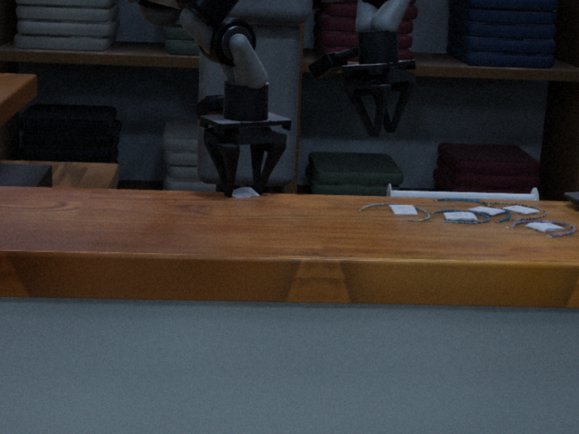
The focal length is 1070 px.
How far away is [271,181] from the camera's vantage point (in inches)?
73.02

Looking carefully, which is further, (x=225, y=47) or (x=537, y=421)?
(x=225, y=47)

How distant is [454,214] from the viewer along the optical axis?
4.358 ft

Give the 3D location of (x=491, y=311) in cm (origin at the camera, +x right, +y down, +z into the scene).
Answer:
(22.2, 10.4, 117.4)

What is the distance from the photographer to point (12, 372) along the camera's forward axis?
1.157 metres

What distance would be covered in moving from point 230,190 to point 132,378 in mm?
302

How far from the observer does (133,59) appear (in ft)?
9.957

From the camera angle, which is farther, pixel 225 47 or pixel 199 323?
pixel 225 47

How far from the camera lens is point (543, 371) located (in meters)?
1.197

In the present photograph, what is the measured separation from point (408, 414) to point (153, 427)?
285 mm

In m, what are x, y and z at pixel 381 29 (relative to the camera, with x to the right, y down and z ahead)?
(0.128, -0.259, 1.482)

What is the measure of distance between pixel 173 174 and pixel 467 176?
34.84 inches

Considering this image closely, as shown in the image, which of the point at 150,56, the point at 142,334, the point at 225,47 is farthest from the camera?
the point at 150,56

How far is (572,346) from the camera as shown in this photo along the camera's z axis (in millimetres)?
1192

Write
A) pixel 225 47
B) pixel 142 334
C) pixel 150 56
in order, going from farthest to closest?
pixel 150 56 → pixel 225 47 → pixel 142 334

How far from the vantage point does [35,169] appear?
2064 mm

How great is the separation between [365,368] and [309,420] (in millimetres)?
86

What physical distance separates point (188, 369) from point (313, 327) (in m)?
0.144

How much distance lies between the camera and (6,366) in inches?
45.46

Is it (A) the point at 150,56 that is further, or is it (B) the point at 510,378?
(A) the point at 150,56

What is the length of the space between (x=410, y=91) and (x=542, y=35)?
68.22 inches

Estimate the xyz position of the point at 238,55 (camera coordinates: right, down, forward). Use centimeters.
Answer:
(-6.1, -19.5, 129.3)

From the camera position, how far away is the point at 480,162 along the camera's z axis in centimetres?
322.9
